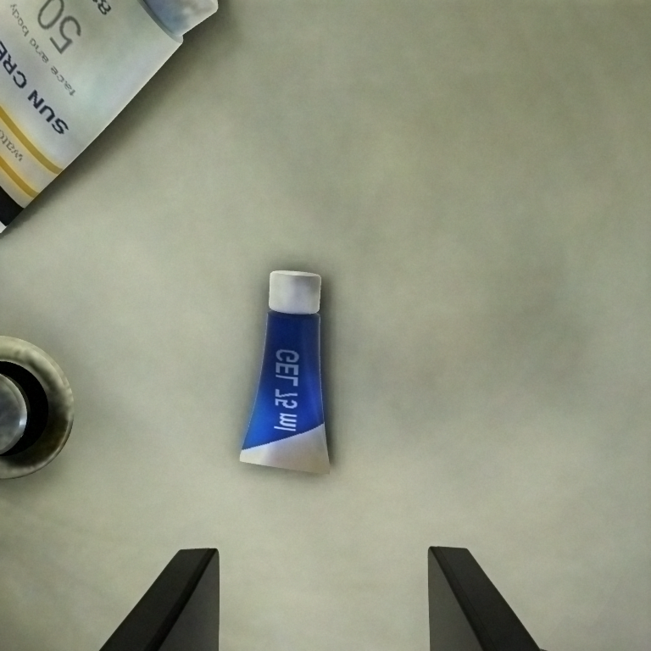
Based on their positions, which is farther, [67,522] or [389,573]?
[67,522]

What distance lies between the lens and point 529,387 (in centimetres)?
15.6

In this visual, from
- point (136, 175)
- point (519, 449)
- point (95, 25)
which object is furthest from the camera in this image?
point (136, 175)

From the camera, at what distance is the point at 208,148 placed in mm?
175

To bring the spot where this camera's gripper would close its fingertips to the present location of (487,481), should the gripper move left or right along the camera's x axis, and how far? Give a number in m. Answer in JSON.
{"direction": "right", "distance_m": 0.061}

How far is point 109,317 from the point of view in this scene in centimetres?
18.7

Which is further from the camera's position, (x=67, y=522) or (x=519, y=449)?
(x=67, y=522)

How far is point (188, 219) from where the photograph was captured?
0.181 metres

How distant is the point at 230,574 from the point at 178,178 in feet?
0.542

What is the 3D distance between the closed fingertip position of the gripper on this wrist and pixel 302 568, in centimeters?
11.0

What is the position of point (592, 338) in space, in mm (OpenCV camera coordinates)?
(89, 4, 146)

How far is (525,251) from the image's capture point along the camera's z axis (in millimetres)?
153

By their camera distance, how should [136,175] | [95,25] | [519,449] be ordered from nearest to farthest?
[95,25], [519,449], [136,175]

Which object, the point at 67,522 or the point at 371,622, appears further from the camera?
the point at 67,522

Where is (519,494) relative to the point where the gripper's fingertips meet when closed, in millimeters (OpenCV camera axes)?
(70, 10, 77)

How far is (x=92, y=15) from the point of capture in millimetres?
130

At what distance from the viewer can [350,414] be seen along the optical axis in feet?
0.586

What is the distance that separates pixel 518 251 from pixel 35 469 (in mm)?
217

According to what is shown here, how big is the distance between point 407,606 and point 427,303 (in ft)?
0.371

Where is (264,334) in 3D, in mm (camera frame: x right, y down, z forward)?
(-26, 4, 183)

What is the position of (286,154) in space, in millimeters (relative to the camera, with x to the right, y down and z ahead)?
(-16, -67, 171)

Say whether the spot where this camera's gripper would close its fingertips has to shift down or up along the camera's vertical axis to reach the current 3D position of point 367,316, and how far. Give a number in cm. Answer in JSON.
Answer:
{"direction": "up", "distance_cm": 5.4}

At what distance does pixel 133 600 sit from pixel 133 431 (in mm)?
68

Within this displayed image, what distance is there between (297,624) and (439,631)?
4.84 inches

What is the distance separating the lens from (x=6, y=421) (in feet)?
0.580

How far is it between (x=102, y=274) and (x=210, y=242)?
49 millimetres

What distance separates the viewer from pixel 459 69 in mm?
148
